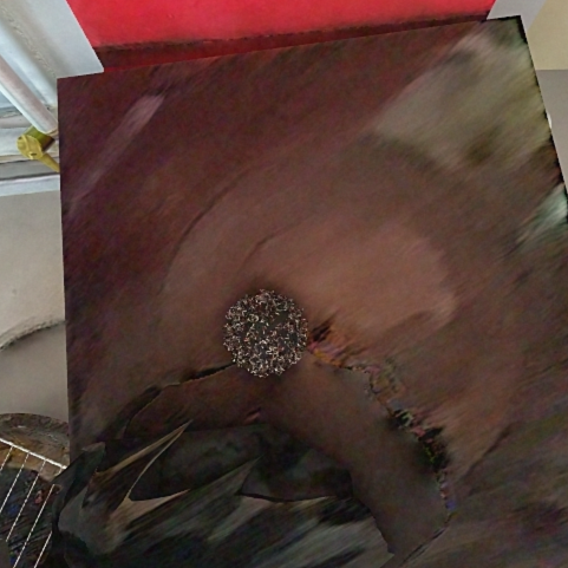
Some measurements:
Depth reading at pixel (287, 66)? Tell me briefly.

Around 50.0 centimeters.

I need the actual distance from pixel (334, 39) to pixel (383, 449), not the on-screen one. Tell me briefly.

~31.3 centimeters

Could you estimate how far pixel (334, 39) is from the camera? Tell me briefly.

Its depth is about 52.6 centimeters.

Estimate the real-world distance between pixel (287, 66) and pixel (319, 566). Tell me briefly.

Straight line: 34.2 centimeters.

